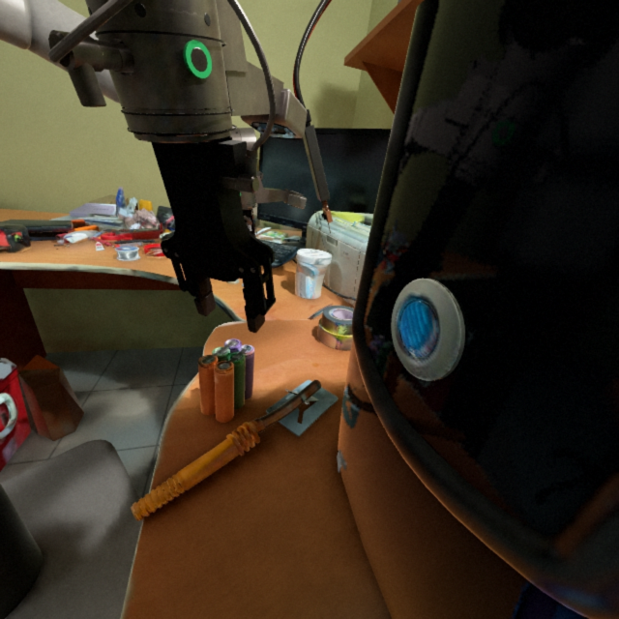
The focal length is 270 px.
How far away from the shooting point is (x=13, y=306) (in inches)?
46.11

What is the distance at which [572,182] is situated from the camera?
0.068 meters

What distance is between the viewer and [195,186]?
173mm

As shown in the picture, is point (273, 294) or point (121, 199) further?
point (121, 199)

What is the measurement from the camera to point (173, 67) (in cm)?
12.4

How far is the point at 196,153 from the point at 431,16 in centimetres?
13.2

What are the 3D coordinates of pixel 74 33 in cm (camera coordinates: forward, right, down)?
(9.6, -8.3, -9.8)

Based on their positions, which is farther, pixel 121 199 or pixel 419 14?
pixel 121 199

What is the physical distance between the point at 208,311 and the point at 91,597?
608mm

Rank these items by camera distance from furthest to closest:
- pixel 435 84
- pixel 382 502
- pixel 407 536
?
pixel 382 502, pixel 407 536, pixel 435 84

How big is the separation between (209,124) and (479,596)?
237 millimetres

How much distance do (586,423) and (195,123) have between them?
192mm

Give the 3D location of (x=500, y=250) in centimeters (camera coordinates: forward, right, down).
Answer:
(8.5, 6.0, -1.8)

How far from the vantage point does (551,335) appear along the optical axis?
0.072m

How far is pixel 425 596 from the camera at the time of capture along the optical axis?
127mm

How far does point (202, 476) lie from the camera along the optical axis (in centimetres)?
21.3

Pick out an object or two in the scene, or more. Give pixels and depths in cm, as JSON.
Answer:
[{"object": "orange soldering iron", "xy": [176, 483], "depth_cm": 20.6}, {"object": "flat metal plate", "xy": [321, 405], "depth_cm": 30.9}, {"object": "pale lavender box", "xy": [93, 207], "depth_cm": 93.3}, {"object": "pink rag", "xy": [144, 215], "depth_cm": 98.4}]

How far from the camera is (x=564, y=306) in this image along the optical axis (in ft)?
0.229
